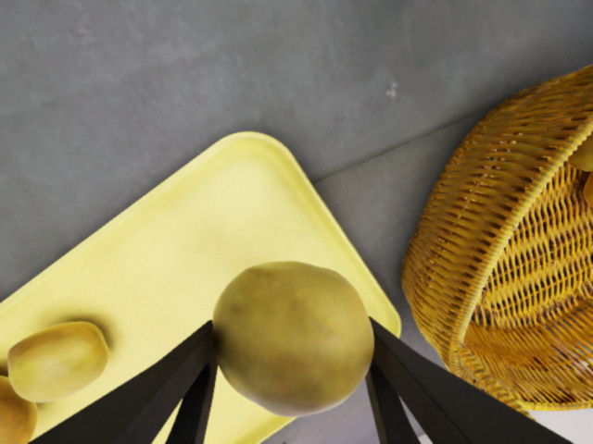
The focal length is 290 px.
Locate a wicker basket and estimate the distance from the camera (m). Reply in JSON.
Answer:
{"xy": [478, 239], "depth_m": 0.164}

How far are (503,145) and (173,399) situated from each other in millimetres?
203

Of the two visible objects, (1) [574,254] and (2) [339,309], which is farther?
(1) [574,254]

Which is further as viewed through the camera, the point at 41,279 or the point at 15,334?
the point at 15,334

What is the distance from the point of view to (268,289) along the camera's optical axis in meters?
0.081

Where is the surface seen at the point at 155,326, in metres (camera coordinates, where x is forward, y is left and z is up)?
(0.220, 0.106, -0.078)

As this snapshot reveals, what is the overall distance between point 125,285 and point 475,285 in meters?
0.221

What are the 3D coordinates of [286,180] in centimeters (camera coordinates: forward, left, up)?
(20.3, 0.7, 2.8)

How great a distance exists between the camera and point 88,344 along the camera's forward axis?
0.609 ft

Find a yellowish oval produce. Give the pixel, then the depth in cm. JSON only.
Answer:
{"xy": [320, 335], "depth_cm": 7.3}

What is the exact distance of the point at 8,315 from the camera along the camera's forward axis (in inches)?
7.64

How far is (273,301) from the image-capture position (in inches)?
3.10

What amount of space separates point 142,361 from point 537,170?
0.939ft

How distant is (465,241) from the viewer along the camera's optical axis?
171mm

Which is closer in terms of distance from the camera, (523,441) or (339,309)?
(523,441)

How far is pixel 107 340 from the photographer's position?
21.7 cm

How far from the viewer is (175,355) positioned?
8.0cm

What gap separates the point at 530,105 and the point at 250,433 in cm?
32.7

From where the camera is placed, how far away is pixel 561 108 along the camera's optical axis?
0.510 ft
